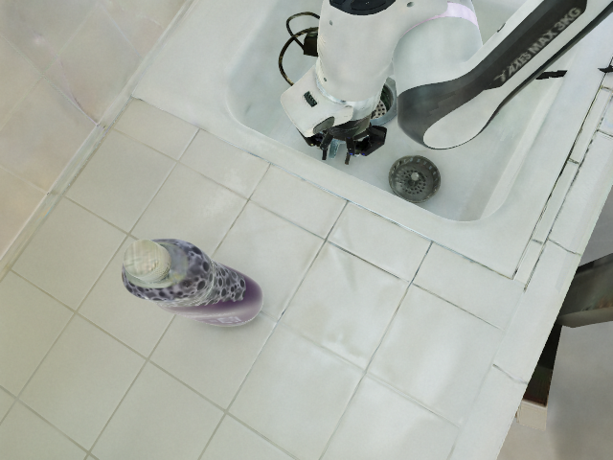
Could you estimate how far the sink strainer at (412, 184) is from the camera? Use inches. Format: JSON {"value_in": 29.3}
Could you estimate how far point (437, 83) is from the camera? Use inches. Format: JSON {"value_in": 17.3}
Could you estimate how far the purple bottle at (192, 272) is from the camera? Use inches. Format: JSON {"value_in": 13.1}
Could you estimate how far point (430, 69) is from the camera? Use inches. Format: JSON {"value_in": 17.7}
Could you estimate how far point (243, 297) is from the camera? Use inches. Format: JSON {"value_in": 16.6}
